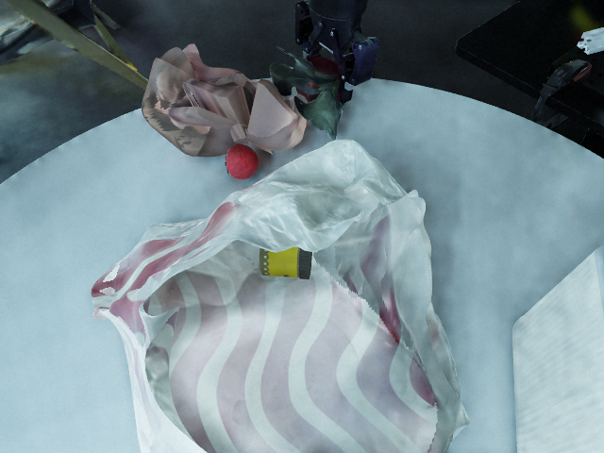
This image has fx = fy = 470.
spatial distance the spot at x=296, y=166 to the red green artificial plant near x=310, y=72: 26.2 cm.
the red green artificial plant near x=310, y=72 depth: 63.3 cm.
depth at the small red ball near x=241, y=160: 58.7 cm.
